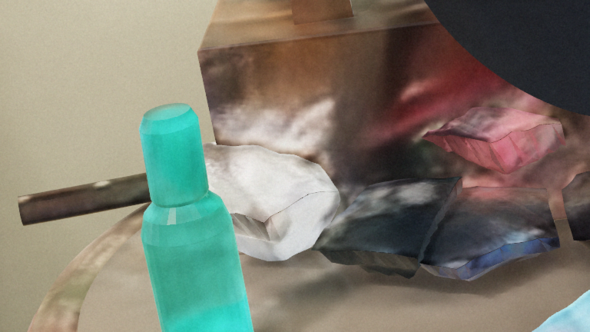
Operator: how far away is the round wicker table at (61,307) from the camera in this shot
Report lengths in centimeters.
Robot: 88.5
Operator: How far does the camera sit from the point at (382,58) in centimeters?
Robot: 86.3
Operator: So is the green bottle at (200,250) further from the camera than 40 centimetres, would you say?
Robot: yes
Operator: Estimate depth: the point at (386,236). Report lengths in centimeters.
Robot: 82.1
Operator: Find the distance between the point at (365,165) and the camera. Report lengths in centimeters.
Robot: 88.7
